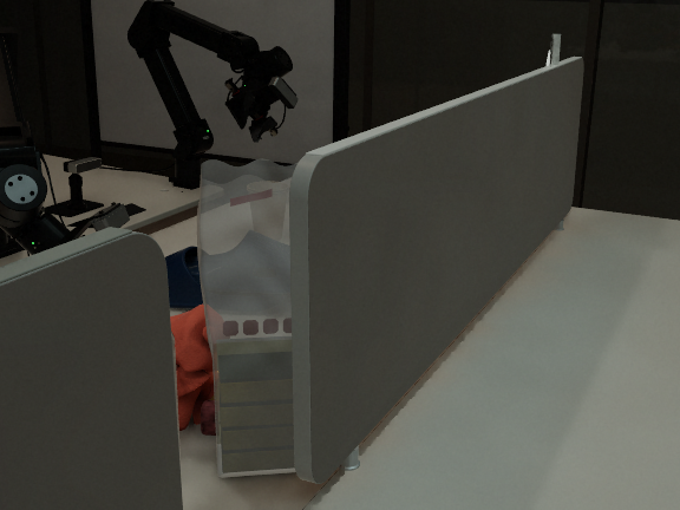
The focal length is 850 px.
How far away does the surface at (453, 367) sit from the point where this was shot?
A. 113 centimetres
B. 170 centimetres
A
Please report the distance between the lens and the surface at (234, 158).
A. 103 centimetres
B. 64 centimetres
C. 168 centimetres
D. 272 centimetres
D
In terms of distance from the camera, by what margin does the surface at (130, 201) exceed the surface at (674, 355)?
A. 44 centimetres
B. 73 centimetres
B
Ranking the surface at (488, 206) and the surface at (522, 463) by distance from the camera, which comes out farther?
A. the surface at (488, 206)
B. the surface at (522, 463)
A
depth from camera for the surface at (136, 73)
A. 508 centimetres
B. 281 centimetres
C. 920 centimetres
B
What is the distance between the surface at (130, 201) and the surface at (136, 73), measured point to point?
A. 50 centimetres
B. 104 centimetres
B
